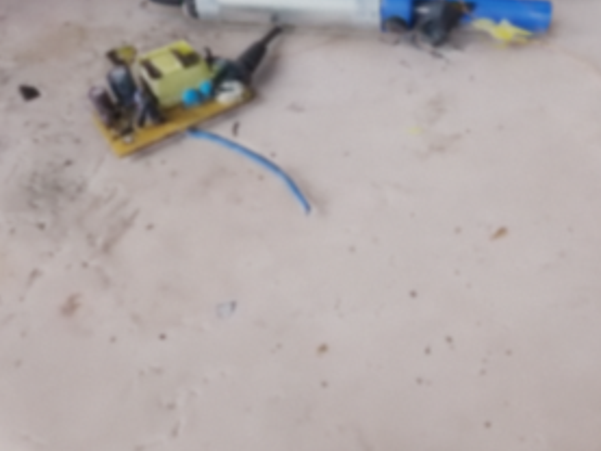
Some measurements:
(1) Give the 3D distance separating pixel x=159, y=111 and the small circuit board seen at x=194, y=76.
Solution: Roughly 20mm
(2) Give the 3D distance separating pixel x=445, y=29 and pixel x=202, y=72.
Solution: Roughly 103mm
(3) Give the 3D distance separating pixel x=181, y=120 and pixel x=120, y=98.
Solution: Roughly 27mm
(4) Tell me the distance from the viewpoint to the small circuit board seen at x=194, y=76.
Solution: Roughly 273mm
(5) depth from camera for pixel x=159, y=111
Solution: Roughly 273mm
